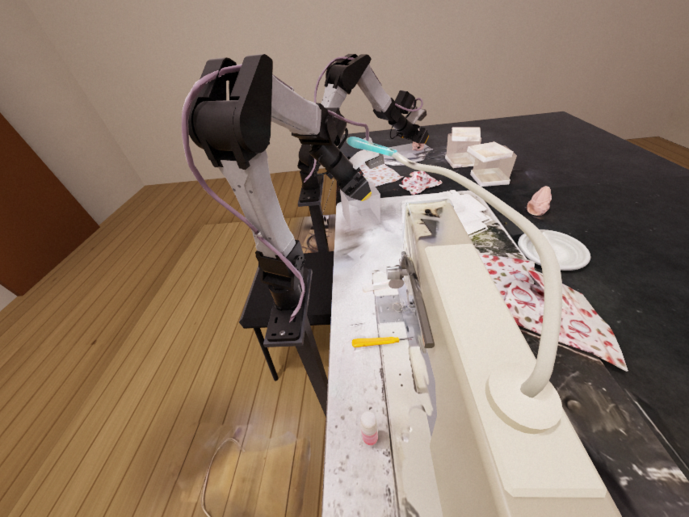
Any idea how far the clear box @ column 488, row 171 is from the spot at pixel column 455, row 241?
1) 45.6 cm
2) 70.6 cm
2
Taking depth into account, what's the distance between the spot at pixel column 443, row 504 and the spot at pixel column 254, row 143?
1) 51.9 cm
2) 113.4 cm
1
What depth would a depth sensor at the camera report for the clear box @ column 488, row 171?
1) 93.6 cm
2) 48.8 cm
1
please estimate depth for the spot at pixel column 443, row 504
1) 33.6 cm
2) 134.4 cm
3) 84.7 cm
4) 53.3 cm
1
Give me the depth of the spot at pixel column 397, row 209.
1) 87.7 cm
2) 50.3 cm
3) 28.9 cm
1
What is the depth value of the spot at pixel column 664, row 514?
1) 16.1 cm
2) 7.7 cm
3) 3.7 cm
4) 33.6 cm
4
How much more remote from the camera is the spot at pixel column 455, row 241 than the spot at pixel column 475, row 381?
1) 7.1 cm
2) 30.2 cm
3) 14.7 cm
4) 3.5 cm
3
